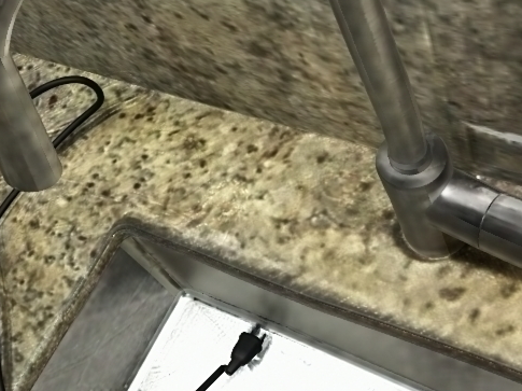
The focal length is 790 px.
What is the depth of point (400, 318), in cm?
55.1
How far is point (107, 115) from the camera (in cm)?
75.4
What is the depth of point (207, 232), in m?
0.647
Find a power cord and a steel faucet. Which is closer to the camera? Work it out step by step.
Power cord: pixel (250, 346), depth ≈ 72.8 cm
Steel faucet: pixel (459, 201), depth ≈ 49.1 cm
Depths: 49.1 < 72.8
Closer: steel faucet
